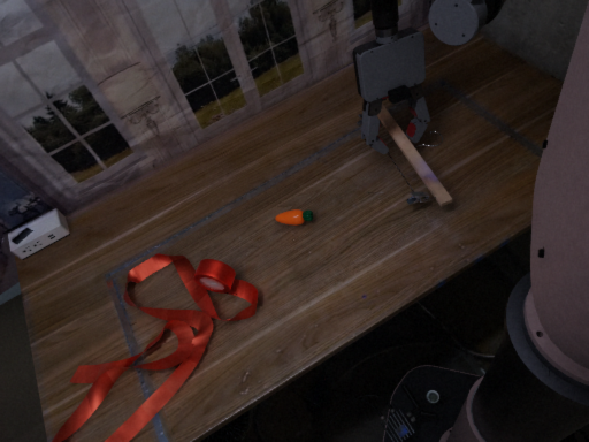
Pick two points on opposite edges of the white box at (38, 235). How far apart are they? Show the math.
True size ≈ 8.4 cm
Edge pixels: (31, 221), (45, 248)
Apparent size = √((45 − 31)² + (248 − 221)²) = 30 px
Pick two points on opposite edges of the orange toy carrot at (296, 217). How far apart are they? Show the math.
True size ≈ 9.0 cm
Edge pixels: (276, 217), (312, 217)
Apparent size = 312 − 276 = 36 px
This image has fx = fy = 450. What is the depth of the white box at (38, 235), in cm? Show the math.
Distance from the camera = focal length × true size ÷ apparent size = 450 × 8.4 ÷ 30 = 126.0 cm
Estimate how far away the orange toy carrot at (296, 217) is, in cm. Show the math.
Distance from the camera = focal length × true size ÷ apparent size = 450 × 9.0 ÷ 36 = 112.5 cm
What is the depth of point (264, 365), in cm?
92.1
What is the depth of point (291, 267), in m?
1.039
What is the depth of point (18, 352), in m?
2.068
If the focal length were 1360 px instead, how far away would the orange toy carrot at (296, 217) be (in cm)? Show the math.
Distance from the camera = focal length × true size ÷ apparent size = 1360 × 9.0 ÷ 36 = 340.0 cm
